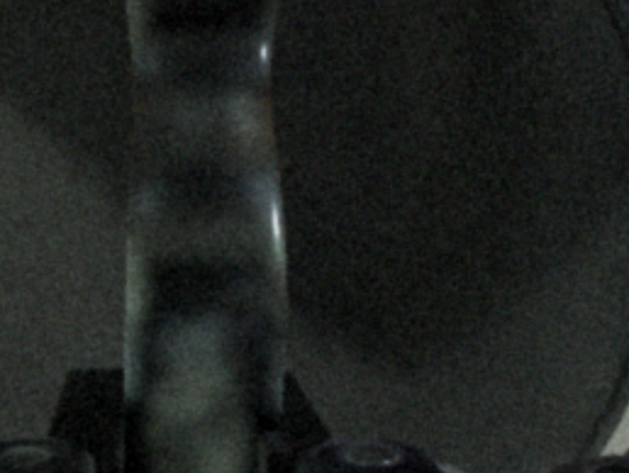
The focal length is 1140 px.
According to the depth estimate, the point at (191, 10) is 5 inches from the camera.
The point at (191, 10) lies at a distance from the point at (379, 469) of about 2 inches.
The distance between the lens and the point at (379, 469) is 4 inches.
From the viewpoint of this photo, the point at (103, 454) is 4 inches away.
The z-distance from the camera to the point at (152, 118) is 5 inches.
